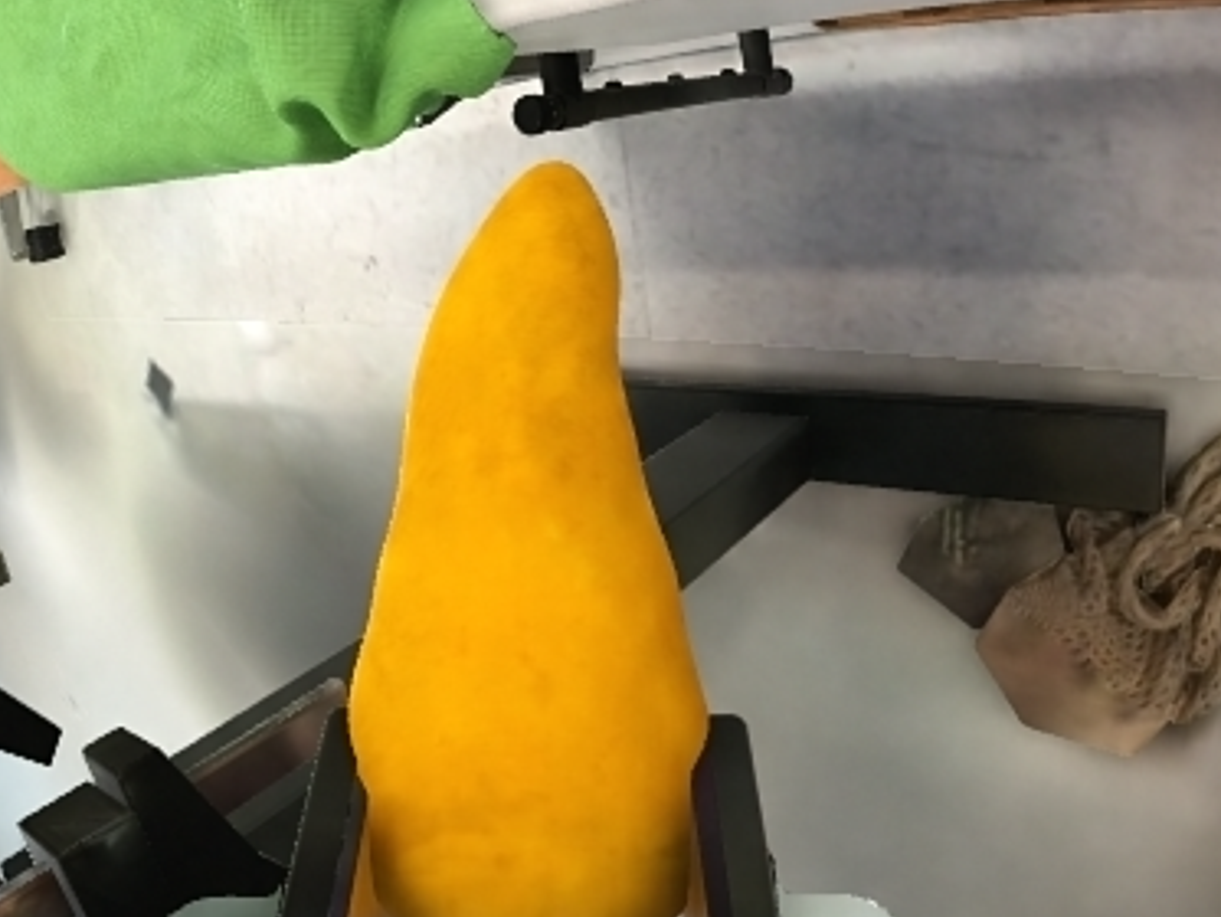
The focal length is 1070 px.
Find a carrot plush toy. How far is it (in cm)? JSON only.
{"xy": [558, 823], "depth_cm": 9.8}
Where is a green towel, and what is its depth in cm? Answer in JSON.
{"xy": [132, 18], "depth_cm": 24.4}
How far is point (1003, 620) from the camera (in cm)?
75.2
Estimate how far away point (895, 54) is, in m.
0.689
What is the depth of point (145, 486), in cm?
154.4
